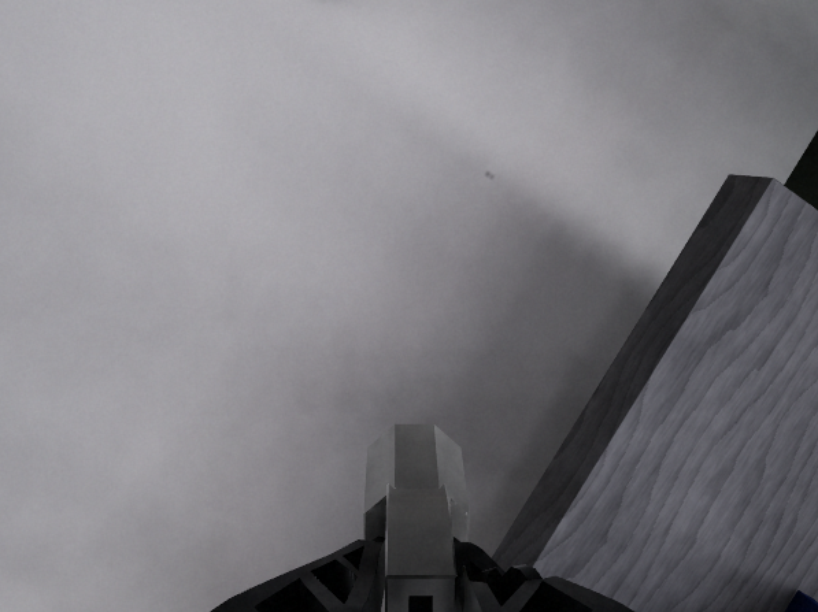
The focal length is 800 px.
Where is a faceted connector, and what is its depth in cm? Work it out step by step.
Location: (425, 493)
Edge pixels: (364, 529), (468, 529)
Size in the image = 468 - 364 = 104 px
Physical size ~ 1.6 cm
Distance from the camera = focal length * physical size / size in the image = 800 * 1.6 / 104 = 12.3 cm
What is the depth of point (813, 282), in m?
0.18
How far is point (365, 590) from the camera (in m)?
0.09
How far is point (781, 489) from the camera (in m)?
0.18
